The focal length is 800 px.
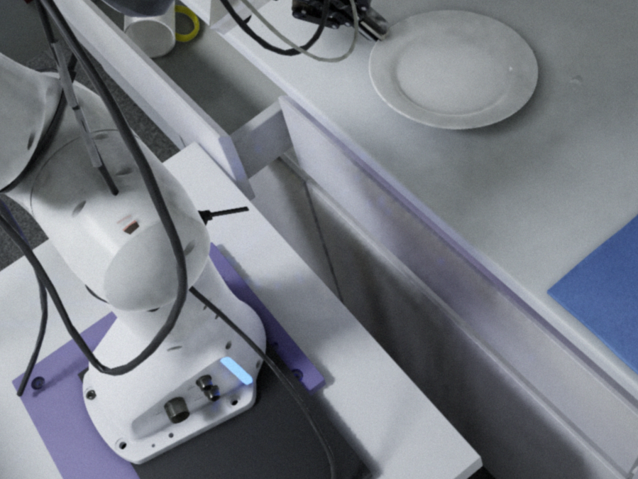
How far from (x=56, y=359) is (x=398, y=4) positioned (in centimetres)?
61.3

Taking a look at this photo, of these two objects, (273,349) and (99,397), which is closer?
(99,397)

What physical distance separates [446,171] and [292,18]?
0.32m

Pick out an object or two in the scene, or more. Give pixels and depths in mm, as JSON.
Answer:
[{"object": "white plate", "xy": [415, 72], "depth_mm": 925}]

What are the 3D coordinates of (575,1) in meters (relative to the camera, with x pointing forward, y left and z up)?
(0.965, -0.306, 0.284)

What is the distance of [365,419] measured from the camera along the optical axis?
890 mm

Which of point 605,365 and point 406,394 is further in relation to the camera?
point 406,394

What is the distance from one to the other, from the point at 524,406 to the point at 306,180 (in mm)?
454

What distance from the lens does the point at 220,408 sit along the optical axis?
89.8cm

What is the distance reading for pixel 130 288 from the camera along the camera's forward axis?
0.59 m

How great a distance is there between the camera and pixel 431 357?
1.27 meters

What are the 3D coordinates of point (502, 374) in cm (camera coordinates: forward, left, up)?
(102.7, -23.4, -17.1)

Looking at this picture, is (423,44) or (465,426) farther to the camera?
(465,426)

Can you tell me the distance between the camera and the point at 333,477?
82.0cm

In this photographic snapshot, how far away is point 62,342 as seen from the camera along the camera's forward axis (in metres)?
1.01

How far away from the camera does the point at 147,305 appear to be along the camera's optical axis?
61.4cm

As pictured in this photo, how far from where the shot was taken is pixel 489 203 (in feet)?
2.75

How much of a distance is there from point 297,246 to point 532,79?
29.46 inches
